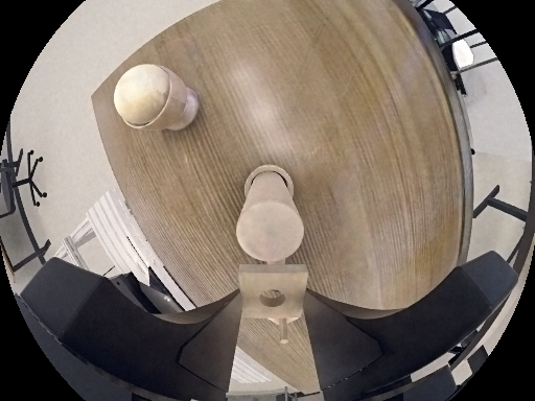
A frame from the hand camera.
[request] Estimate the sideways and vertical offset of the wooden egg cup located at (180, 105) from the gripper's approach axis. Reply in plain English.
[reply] Move the gripper 63 mm to the left and 121 mm up.
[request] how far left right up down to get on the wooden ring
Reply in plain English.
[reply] 0 mm to the left and 69 mm up.
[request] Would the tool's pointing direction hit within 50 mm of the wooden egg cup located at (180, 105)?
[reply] No
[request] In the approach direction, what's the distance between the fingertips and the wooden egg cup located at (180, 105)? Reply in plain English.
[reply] Roughly 47 mm ahead of the tips.
